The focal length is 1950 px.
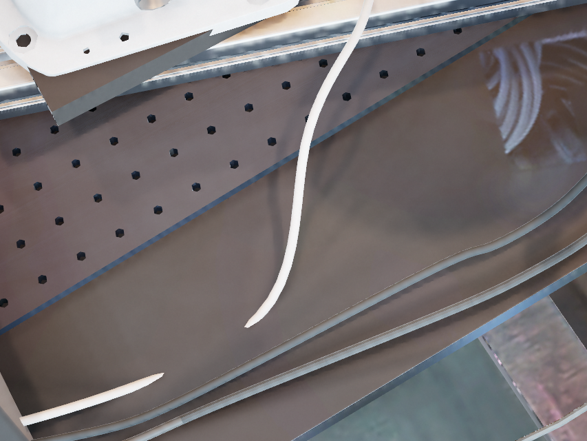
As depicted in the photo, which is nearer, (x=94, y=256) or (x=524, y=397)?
(x=94, y=256)

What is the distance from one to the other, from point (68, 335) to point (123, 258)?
2.09 inches

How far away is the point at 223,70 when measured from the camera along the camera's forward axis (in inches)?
44.24

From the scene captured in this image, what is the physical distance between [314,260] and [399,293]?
0.170 ft

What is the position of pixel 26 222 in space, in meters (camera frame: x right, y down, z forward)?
(-0.152, 0.001, 1.109)

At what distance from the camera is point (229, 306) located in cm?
109.1

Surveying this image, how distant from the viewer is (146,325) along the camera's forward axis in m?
1.09

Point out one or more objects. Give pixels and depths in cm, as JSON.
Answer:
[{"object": "cord", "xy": [400, 332], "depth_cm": 106.0}]

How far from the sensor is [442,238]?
109.5 cm

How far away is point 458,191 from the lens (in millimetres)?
1104

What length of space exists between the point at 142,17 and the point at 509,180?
226 millimetres

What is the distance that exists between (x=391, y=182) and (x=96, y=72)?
0.588 ft

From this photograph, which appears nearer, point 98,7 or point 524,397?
point 98,7

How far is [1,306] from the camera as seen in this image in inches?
43.25

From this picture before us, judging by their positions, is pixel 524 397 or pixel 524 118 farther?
pixel 524 397

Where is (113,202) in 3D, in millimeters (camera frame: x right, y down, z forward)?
(-102, -10, 1109)

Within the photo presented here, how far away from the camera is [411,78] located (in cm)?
112.2

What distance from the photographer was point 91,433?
1.06 m
